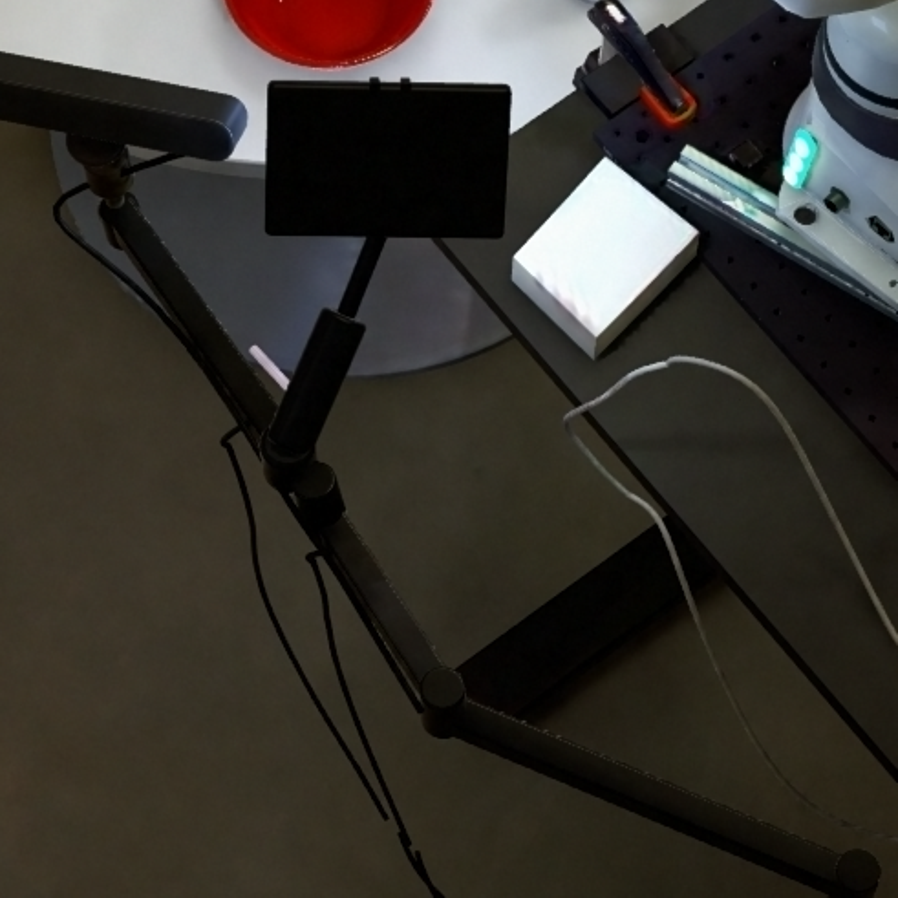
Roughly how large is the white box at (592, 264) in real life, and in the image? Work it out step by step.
Physical size ≈ 11.1 cm
Edge pixels: (546, 313), (656, 199)
Size in the image = √((656 - 546)² + (313 - 199)²) = 158 px
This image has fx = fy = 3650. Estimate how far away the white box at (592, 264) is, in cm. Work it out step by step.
Depth = focal length · physical size / size in the image = 3650 · 11.1 / 158 = 256.4 cm
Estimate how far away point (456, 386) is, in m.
3.48
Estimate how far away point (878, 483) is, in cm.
250.2
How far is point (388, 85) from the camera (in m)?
2.12
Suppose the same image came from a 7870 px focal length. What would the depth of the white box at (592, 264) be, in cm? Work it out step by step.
Depth = focal length · physical size / size in the image = 7870 · 11.1 / 158 = 552.9 cm
